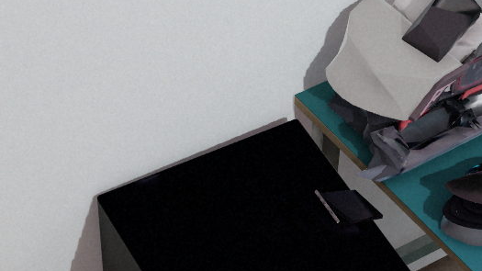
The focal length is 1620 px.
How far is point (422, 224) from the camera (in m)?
2.588
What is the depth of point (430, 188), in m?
2.622
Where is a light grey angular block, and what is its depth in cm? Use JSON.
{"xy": [389, 84], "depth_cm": 255.2}
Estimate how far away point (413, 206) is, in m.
2.598
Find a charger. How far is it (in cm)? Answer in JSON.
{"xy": [444, 11], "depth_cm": 257.9}
